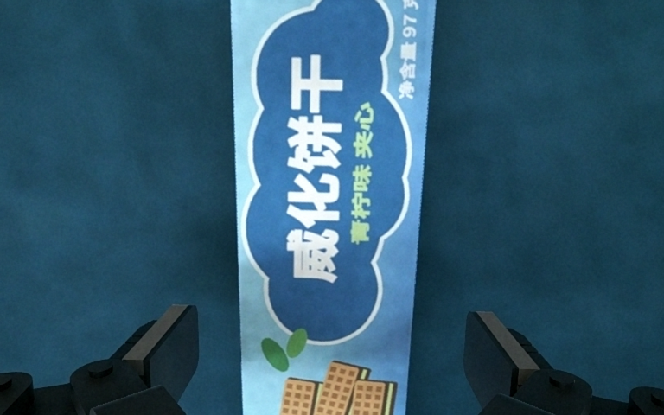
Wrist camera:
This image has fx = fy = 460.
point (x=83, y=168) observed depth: 18 cm
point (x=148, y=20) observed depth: 17 cm
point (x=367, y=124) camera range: 13 cm
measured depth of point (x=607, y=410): 10 cm
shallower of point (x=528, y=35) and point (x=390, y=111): Point (x=390, y=111)
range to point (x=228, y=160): 18 cm
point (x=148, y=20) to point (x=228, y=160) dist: 6 cm
